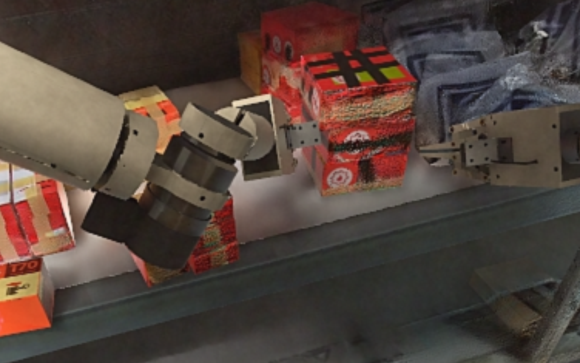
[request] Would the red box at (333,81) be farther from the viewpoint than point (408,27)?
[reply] No
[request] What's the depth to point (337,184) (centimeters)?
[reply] About 71.7 cm
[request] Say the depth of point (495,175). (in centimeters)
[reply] About 61.2 cm
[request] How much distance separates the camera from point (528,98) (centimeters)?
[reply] About 71.4 cm
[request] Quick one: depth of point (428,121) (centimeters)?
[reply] About 75.0 cm
